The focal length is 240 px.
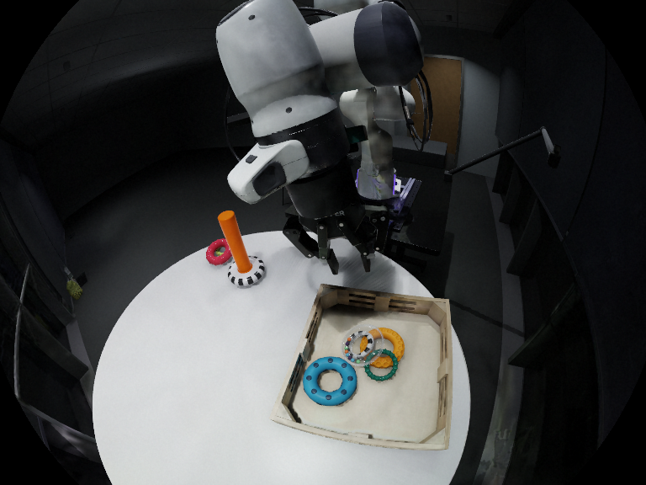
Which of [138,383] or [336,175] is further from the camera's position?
[138,383]

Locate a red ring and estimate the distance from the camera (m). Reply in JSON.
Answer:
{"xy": [219, 243], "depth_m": 0.687}

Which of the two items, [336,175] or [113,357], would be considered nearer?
[336,175]

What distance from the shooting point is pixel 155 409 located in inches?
12.53

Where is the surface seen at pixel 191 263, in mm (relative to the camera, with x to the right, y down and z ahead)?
(-423, 66, 679)

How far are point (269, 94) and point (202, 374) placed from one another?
504 mm

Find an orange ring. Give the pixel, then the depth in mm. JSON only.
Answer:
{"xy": [395, 339], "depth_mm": 417}

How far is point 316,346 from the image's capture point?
0.445m

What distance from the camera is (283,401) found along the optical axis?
0.323 metres

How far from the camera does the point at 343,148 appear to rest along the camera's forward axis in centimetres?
21.1

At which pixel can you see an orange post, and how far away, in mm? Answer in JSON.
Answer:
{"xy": [244, 274], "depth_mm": 589}

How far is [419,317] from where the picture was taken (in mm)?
472

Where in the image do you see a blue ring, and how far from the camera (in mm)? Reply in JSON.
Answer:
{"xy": [318, 398], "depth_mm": 338}

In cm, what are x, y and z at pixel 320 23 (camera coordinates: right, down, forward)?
(-0.3, -23.0, 17.5)

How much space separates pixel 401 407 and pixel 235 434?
0.977 ft

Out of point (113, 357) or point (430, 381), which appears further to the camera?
point (113, 357)

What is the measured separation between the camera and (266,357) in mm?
433

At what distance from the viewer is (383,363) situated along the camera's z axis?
0.382 meters

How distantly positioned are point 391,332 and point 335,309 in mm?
139

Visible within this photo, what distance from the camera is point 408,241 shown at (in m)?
0.717

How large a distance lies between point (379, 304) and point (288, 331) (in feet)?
0.664
